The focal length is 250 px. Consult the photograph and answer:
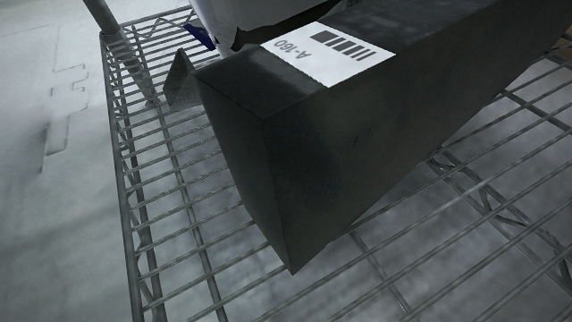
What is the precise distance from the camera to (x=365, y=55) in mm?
102

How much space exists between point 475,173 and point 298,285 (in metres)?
0.20

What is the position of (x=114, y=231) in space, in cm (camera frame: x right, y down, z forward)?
(-22.7, 9.3, 32.7)

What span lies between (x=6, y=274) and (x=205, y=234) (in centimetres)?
24.3

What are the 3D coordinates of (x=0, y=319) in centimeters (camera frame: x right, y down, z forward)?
(-31.6, 17.5, 27.2)

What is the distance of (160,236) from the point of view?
31.9cm

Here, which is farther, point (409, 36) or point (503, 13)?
point (503, 13)

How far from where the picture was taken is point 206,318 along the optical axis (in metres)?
0.26

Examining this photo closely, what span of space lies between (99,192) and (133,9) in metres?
0.69

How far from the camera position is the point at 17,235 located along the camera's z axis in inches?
13.08

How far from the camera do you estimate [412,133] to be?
0.512 ft

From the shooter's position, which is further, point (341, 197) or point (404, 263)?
point (404, 263)

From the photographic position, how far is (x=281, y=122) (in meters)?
0.09

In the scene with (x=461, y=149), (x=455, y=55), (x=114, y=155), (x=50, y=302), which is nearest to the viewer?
(x=455, y=55)

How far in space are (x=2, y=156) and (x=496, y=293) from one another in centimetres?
74.0

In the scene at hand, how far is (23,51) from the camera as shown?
2.132 ft

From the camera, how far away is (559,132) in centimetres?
38.1
